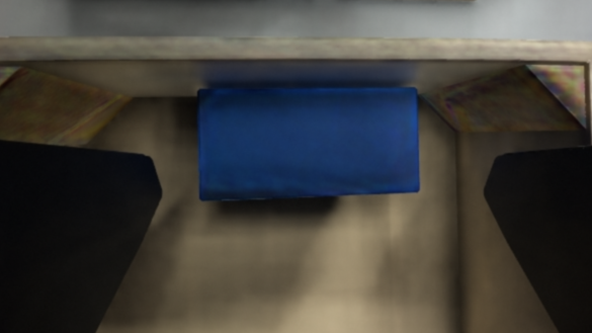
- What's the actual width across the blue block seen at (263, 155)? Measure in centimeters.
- 2.8 cm
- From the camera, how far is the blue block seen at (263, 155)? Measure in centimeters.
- 9.8 cm
